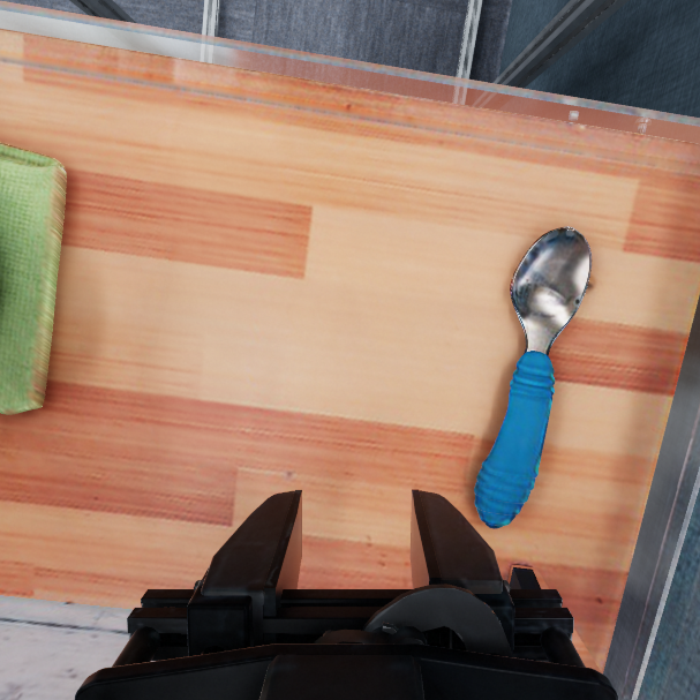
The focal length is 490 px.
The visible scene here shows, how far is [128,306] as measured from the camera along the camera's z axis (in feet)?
0.71

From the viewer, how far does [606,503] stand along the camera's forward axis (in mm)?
235

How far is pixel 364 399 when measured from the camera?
8.82 inches

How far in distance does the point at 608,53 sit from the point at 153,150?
420mm

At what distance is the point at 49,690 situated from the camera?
20.9cm

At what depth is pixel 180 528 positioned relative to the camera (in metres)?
0.24

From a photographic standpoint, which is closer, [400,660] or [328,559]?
[400,660]

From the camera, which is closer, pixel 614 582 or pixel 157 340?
pixel 157 340

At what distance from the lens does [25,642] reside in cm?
22.8

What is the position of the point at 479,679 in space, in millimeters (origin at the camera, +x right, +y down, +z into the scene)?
(24, 62, 95)

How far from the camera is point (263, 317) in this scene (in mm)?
215

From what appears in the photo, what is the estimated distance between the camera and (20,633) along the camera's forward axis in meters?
0.23

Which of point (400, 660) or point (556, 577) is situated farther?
point (556, 577)

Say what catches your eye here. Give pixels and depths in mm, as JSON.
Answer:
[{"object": "spoon", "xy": [561, 287], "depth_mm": 208}]

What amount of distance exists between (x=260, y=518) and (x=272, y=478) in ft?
0.30

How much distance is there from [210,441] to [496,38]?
848 millimetres

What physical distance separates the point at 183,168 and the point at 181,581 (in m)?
0.19

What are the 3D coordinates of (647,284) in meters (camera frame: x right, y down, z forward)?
(0.131, -0.029, 0.209)
